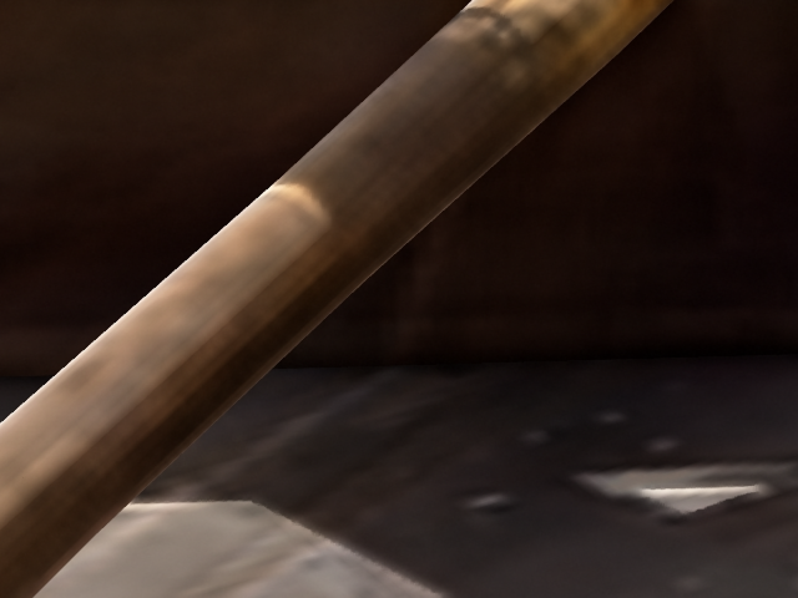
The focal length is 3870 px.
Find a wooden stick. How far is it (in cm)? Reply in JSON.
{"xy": [114, 412], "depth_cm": 58.6}
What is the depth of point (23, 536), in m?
0.57
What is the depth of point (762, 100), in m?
0.68
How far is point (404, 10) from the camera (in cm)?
66.9
